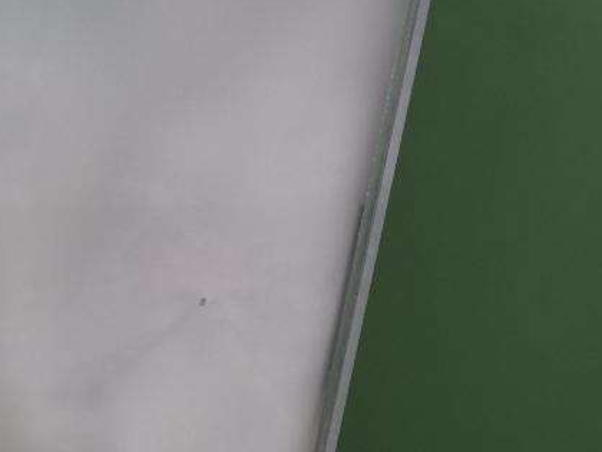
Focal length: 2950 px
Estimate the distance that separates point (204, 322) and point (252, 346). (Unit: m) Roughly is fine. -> 0.1 m.
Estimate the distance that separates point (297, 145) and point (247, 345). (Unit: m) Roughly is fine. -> 0.3 m.
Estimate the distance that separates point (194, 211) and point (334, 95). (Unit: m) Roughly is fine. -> 0.3 m.
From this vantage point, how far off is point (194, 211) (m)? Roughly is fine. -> 4.1 m.
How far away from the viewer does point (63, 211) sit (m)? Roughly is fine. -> 3.9 m.
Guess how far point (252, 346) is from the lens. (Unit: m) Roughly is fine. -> 4.2 m.
